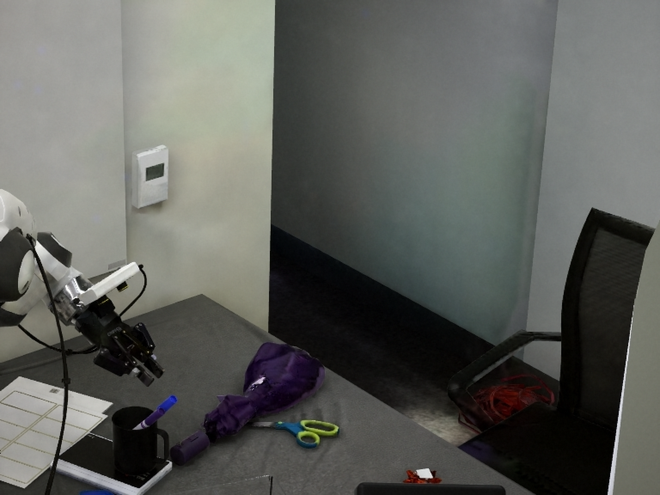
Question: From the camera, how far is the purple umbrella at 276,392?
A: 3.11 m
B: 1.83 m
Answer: A: 3.11 m

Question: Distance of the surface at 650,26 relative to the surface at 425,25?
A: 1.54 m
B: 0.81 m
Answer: B: 0.81 m

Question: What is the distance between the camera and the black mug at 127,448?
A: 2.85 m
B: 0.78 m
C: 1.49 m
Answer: A: 2.85 m

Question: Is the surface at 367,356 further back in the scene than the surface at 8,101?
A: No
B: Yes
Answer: B: Yes

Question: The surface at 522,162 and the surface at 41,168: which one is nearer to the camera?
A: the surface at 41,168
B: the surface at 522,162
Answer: A: the surface at 41,168

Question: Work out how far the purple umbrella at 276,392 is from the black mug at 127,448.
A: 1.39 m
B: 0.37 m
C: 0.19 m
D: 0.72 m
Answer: B: 0.37 m

